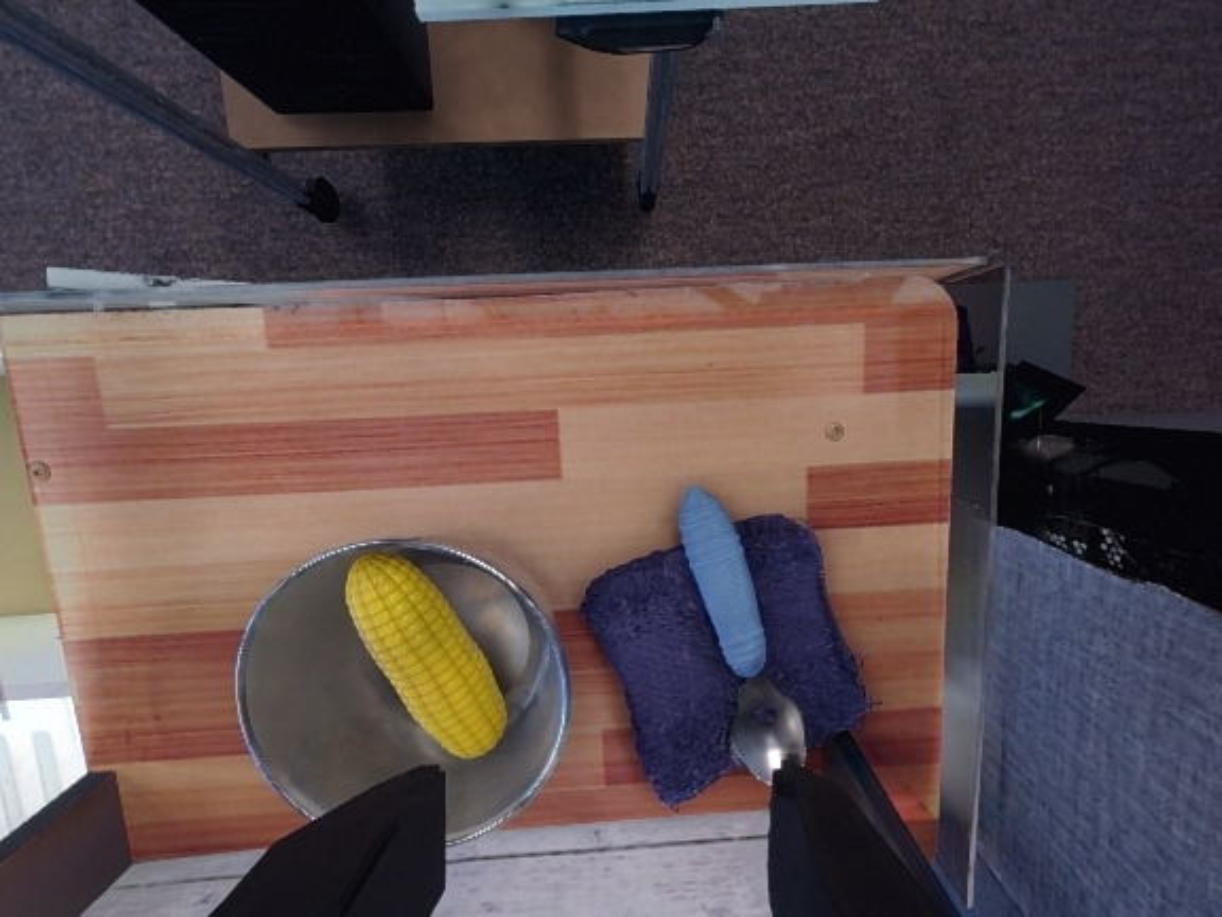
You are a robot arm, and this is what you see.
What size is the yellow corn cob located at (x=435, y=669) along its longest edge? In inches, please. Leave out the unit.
3.7
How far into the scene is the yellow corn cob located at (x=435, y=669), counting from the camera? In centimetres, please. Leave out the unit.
19.0
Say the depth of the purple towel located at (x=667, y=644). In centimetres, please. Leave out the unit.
22.1
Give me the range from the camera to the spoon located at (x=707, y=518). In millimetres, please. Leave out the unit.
211
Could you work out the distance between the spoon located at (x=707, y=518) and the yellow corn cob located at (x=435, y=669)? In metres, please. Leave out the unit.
0.117
